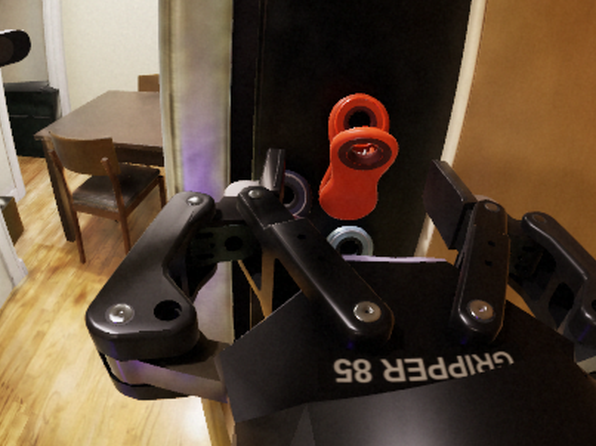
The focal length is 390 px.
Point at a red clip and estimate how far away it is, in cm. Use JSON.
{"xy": [357, 164], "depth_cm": 18.9}
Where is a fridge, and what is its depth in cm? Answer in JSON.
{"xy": [190, 21], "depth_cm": 19.3}
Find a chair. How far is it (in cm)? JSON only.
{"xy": [123, 189], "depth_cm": 192.7}
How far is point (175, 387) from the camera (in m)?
0.071
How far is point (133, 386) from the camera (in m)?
0.073
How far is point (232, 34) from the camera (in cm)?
19.9
